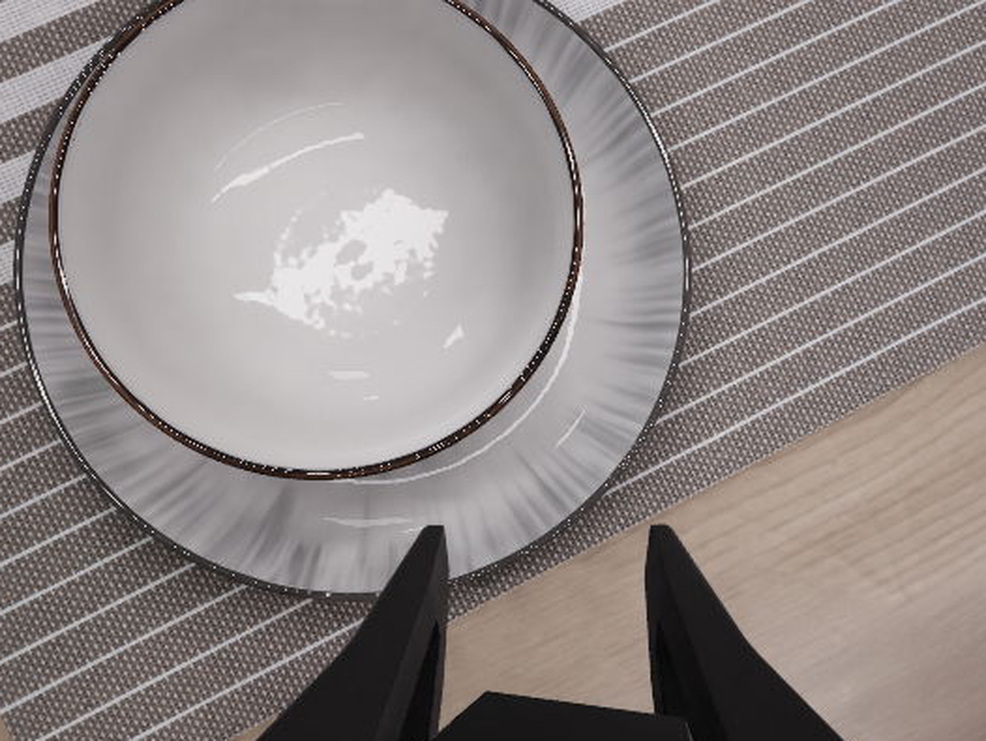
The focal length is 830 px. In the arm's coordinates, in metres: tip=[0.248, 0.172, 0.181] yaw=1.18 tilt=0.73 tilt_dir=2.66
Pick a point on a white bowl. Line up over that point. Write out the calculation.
White bowl: at (325, 205)
Spot straight below the gripper: (516, 494)
Gap right in the image ≈ -0.055 m
Gap up in the image ≈ 0.082 m
Image right, in the arm's axes = (cos(yaw), sin(yaw)) = (cos(1.18), sin(1.18)) = (0.381, 0.925)
Image up, in the arm's axes = (-sin(yaw), cos(yaw)) = (-0.925, 0.381)
Move = gap right × image right + gap up × image up = -0.055 × (0.381, 0.925) + 0.082 × (-0.925, 0.381) = (-0.097, -0.020) m
Target = tip + move = (0.248, 0.172) + (-0.097, -0.020) = (0.151, 0.152) m
Length of the move = √((-0.097)² + (-0.020)²) = 0.099 m
Lined up already (within 0.02 m)? 0.099 ≥ 0.02, so no
